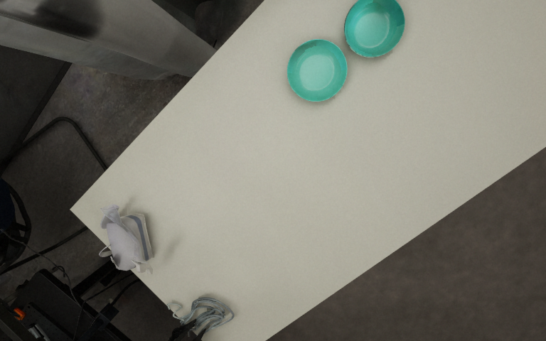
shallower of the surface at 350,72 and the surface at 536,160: the surface at 350,72
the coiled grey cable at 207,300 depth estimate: 94.3cm
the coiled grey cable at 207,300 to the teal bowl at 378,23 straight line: 93.8cm
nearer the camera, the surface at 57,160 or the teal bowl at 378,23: the teal bowl at 378,23
